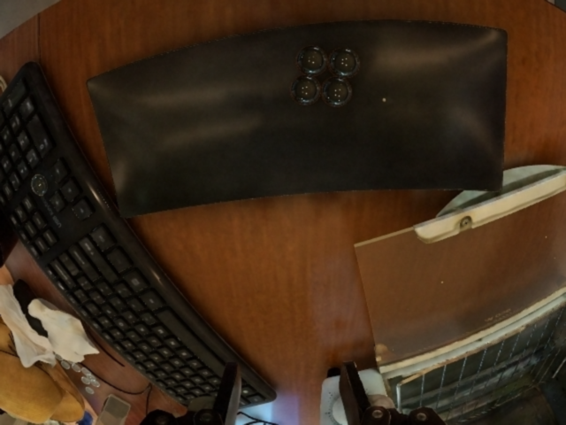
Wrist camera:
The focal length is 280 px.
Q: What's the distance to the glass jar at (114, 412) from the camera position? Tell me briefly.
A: Roughly 0.341m.
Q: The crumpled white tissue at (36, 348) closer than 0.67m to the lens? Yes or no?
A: Yes
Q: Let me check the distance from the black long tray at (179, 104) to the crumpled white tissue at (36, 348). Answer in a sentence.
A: It comes to 0.441m.
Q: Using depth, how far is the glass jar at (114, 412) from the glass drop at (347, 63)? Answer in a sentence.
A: It's about 0.582m.
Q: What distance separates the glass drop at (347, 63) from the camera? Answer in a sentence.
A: Its depth is about 0.135m.
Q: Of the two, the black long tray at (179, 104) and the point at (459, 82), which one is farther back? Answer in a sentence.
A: The farther one is the black long tray at (179, 104).
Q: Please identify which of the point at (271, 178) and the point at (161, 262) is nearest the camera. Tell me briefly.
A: Looks like the point at (271, 178).
